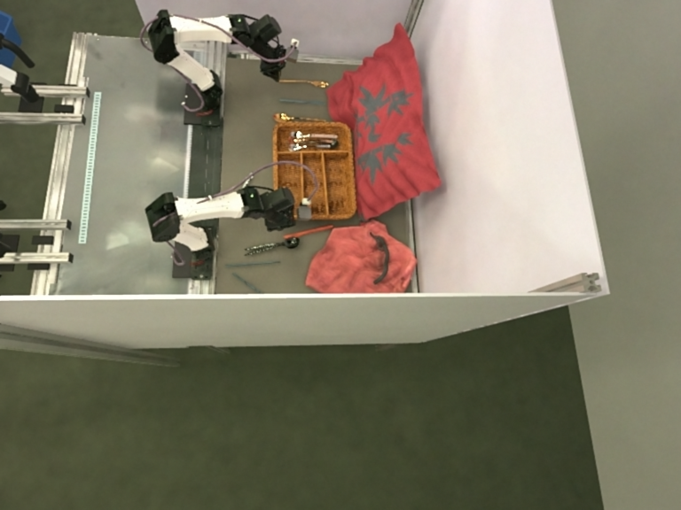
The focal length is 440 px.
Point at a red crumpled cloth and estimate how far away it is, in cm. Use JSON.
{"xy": [354, 258], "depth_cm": 159.9}
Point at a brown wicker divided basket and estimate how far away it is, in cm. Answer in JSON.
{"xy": [345, 156], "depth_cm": 172.9}
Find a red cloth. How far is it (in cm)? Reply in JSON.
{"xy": [370, 113], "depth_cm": 160.0}
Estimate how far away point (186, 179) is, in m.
1.64
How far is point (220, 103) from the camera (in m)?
1.72
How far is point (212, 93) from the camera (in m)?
1.60
